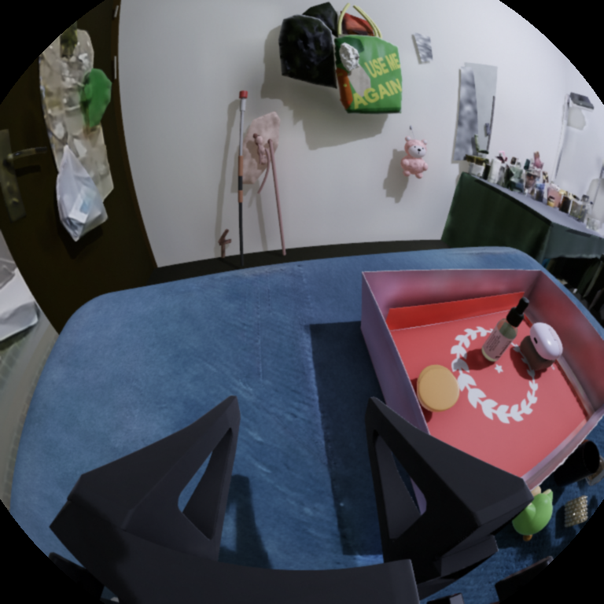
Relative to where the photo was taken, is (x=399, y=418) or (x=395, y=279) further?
(x=395, y=279)

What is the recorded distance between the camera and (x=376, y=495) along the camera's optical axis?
76 millimetres

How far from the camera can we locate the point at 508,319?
0.639 ft

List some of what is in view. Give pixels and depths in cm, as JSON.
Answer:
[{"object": "tan round lid", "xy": [439, 394], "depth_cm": 17.4}, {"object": "small glass bottle", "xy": [502, 334], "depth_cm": 20.0}, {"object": "white earbud case", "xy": [539, 337], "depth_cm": 19.6}]

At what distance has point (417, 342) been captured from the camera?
25.5 cm

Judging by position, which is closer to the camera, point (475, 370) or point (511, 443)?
point (511, 443)

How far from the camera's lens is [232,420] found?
0.092 m

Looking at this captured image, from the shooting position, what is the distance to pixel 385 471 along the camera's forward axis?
78 mm

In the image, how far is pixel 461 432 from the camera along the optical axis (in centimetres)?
17.0

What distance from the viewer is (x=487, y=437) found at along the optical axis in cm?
16.1

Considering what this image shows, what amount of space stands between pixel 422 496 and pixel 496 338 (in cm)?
17.9

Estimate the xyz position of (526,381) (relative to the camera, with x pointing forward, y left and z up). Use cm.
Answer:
(19.8, -26.5, -9.3)

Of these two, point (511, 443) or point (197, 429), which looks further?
point (511, 443)

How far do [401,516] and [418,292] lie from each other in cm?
23.5

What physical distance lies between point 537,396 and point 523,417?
0.142 feet

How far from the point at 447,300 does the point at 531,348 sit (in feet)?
0.441

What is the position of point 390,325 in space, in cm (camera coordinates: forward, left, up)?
(26.5, -9.9, -2.6)

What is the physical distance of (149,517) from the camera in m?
0.031
